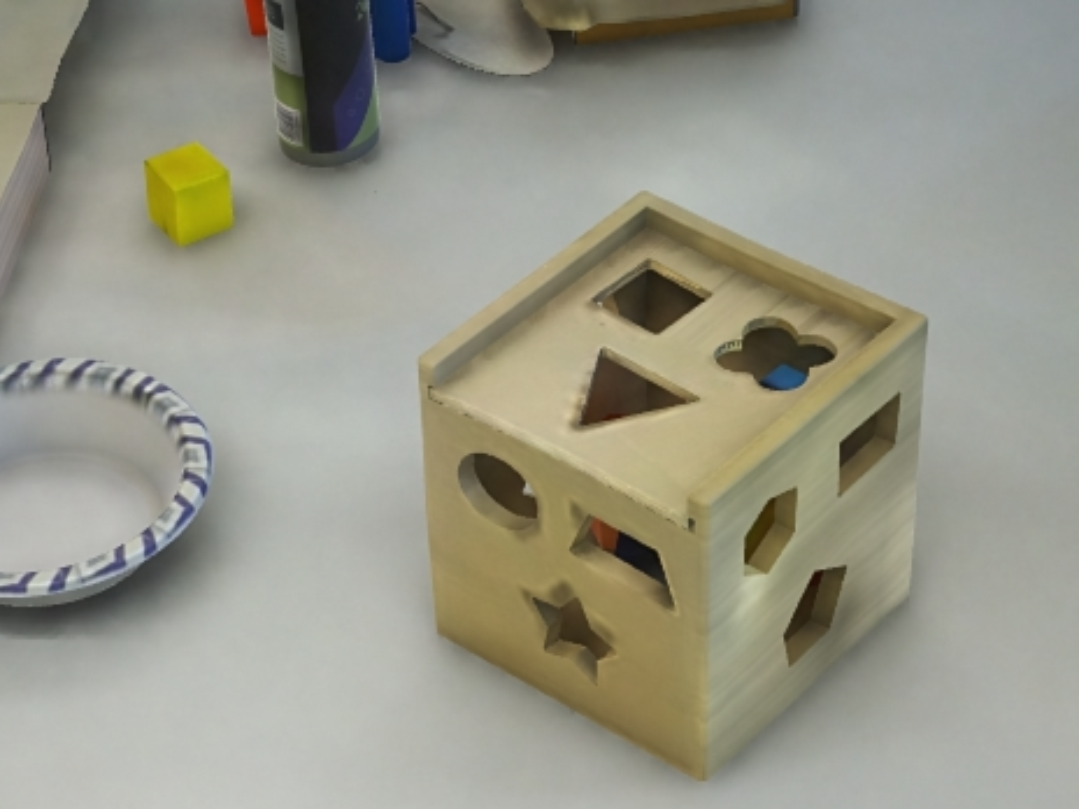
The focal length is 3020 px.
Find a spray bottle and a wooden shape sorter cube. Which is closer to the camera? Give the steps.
Spray bottle: at (317, 47), depth ≈ 143.0 cm
Wooden shape sorter cube: at (682, 682), depth ≈ 114.1 cm
Comparison: 114.1 < 143.0
Closer to the camera: wooden shape sorter cube
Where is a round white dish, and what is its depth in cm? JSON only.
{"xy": [22, 500], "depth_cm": 132.4}
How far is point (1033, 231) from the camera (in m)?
1.399
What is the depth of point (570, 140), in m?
1.482
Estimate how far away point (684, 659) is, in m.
1.132
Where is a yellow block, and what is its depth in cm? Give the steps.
Pixel: (173, 177)
Endpoints: (174, 149), (204, 238)
Span in the image = √((204 − 174)² + (238 − 149)²) = 94 px
Physical span ≈ 4.5 cm
Depth = focal length × physical span ÷ span in the image = 3020 × 4.5 ÷ 94 = 144.6 cm
